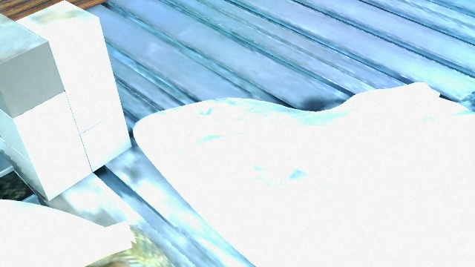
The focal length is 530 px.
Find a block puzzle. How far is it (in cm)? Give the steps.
Position in the image: (101, 144)
Opposite edges: (85, 153), (127, 128)
Apparent span = √((127 - 85)² + (153 - 128)²) = 49 px
Physical span ≈ 3.0 cm
Distance = focal length · physical span / apparent span = 530 · 3.0 / 49 = 32.4 cm
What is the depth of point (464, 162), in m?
0.295
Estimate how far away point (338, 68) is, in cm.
38.8
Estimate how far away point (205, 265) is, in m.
0.275
